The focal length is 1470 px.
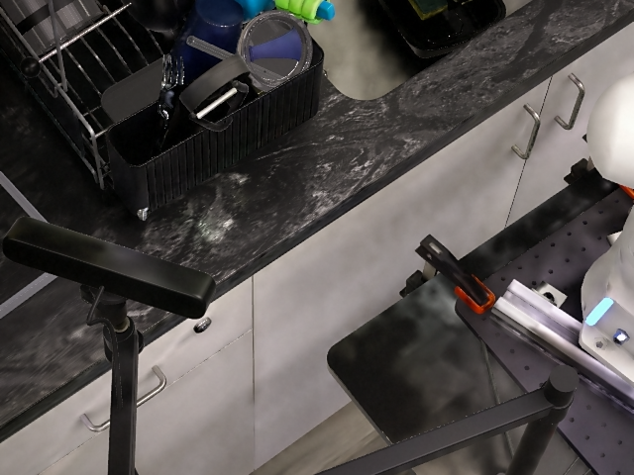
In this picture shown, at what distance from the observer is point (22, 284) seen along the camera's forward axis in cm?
165.3

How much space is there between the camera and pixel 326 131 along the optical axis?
176.3cm

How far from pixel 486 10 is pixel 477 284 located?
1.613ft

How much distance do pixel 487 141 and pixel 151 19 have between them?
512 mm

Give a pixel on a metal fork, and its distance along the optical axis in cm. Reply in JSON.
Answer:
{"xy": [167, 90], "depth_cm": 157.6}

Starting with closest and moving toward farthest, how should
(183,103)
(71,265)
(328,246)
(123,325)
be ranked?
(71,265) → (123,325) → (183,103) → (328,246)

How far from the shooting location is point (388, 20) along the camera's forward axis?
2.023 meters

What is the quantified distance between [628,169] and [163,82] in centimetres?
52.3

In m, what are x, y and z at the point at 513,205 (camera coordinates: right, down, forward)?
(0.294, -0.048, 2.193)

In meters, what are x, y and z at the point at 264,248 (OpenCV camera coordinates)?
(-0.061, 0.013, 1.685)

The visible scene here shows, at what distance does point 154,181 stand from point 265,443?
31.34 inches

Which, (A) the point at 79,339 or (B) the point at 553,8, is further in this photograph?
(B) the point at 553,8

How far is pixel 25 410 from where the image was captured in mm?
1582

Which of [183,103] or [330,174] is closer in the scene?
[183,103]

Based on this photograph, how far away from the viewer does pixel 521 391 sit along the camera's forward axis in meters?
1.646

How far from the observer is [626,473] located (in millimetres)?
1593

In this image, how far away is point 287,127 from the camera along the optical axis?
1.693m

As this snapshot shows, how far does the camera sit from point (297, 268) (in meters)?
1.813
